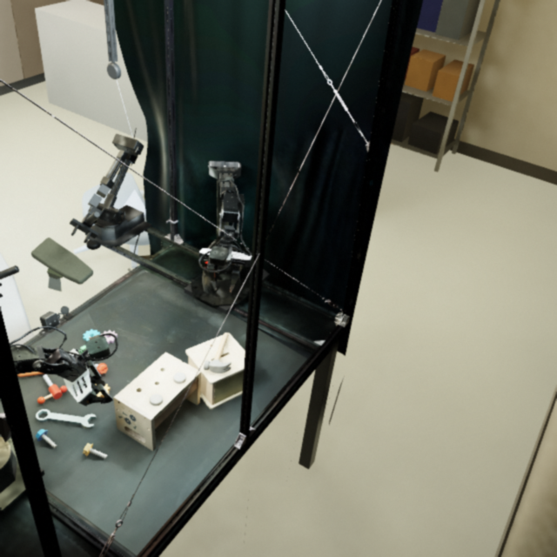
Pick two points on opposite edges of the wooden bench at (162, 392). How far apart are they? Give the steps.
Actual span ≈ 24.7 cm
Endpoints: (124, 433), (189, 365)
Span in the image = √((189 - 124)² + (433 - 365)²) = 94 px
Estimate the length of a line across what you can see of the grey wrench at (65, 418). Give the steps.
Actual span ≈ 14.5 cm
Endpoints: (35, 415), (88, 421)
Span in the image = √((88 - 35)² + (421 - 415)²) = 53 px
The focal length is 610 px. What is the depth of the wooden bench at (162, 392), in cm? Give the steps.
Depth = focal length · actual span / span in the image = 610 · 24.7 / 94 = 160.3 cm
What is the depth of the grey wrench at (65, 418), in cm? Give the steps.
Depth = focal length · actual span / span in the image = 610 · 14.5 / 53 = 166.9 cm
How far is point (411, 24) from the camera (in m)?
1.499
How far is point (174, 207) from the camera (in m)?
2.261
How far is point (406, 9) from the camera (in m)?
1.482
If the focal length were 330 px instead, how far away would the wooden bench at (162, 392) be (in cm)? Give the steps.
Depth = focal length · actual span / span in the image = 330 · 24.7 / 94 = 86.7 cm
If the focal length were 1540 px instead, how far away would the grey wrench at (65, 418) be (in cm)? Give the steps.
Depth = focal length · actual span / span in the image = 1540 · 14.5 / 53 = 421.3 cm
